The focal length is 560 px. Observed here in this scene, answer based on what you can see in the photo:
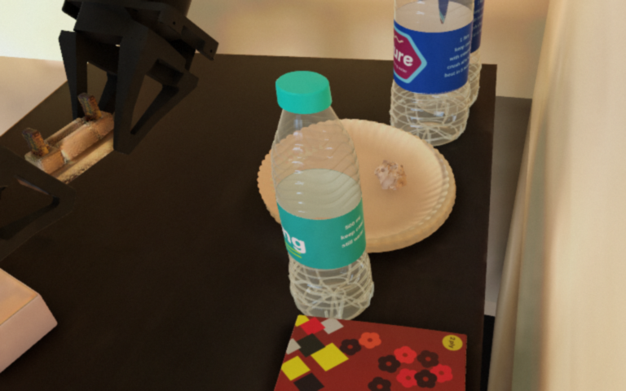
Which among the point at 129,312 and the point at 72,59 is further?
the point at 129,312

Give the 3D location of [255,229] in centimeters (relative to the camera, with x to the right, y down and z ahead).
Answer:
(-5.8, 3.4, 57.0)

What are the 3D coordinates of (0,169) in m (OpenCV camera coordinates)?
(-0.158, -0.013, 0.285)

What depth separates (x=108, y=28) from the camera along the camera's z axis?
0.390 meters

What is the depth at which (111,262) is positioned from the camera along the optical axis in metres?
0.552

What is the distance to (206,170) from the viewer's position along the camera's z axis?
2.151 feet

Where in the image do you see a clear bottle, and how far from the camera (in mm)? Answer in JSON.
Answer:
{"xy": [313, 248], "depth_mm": 410}

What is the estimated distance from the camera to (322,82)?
1.167 ft

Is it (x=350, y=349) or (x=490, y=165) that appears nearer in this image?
(x=350, y=349)

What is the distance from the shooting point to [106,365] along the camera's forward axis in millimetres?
460

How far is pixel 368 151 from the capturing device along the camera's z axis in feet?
2.044

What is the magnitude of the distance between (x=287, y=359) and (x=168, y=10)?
0.264 meters

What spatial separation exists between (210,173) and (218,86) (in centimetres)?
20.9

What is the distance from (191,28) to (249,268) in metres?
0.229

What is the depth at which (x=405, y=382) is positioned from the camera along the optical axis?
15.66 inches

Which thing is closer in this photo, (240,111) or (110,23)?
(110,23)

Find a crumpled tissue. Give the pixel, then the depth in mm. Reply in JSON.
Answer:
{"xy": [387, 173], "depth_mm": 550}

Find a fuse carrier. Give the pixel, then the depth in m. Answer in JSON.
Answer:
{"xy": [57, 155], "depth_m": 0.371}

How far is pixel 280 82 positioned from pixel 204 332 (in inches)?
9.21

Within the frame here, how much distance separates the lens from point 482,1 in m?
0.614
